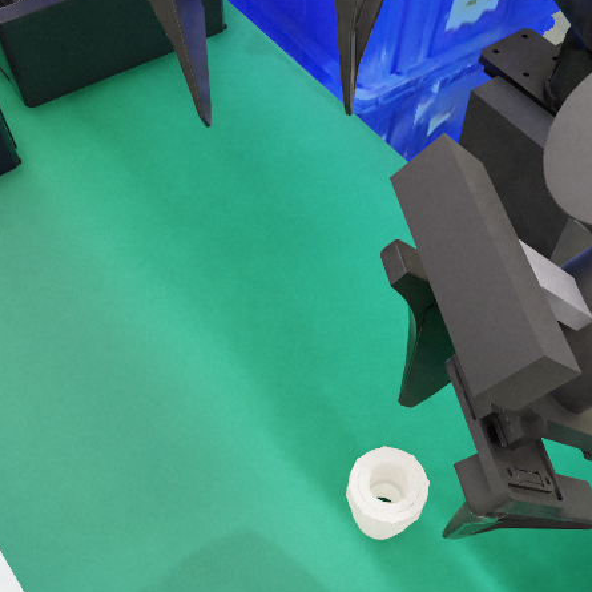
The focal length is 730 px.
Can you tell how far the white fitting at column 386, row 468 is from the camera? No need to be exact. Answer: 0.41 m
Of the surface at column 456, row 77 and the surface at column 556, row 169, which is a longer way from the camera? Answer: The surface at column 456, row 77
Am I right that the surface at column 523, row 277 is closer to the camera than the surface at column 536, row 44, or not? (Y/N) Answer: Y
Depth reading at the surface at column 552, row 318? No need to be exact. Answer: 0.22 m
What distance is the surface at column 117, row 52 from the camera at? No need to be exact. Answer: 0.66 m
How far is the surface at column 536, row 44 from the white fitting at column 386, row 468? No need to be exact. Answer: 0.48 m
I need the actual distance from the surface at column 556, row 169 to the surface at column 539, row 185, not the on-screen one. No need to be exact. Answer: 0.46 m
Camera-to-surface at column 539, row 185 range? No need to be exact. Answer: 0.66 m
